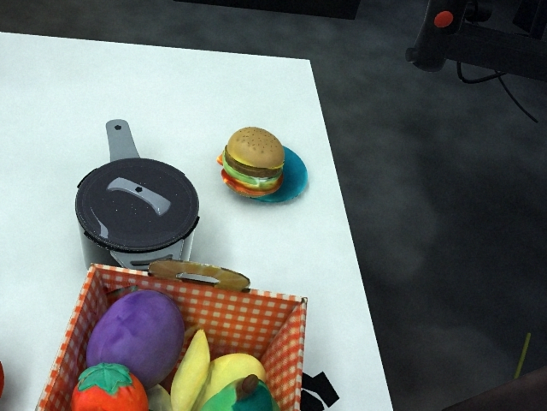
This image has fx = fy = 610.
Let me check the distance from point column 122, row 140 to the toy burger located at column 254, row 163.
around 0.141 m
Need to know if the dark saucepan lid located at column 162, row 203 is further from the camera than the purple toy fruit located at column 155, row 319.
yes
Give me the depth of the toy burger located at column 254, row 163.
around 0.662 m
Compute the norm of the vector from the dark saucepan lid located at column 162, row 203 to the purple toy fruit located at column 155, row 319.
around 0.125 m
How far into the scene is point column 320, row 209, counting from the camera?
around 0.714 m
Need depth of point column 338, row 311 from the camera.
around 0.625 m
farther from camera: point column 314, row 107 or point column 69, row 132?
point column 314, row 107
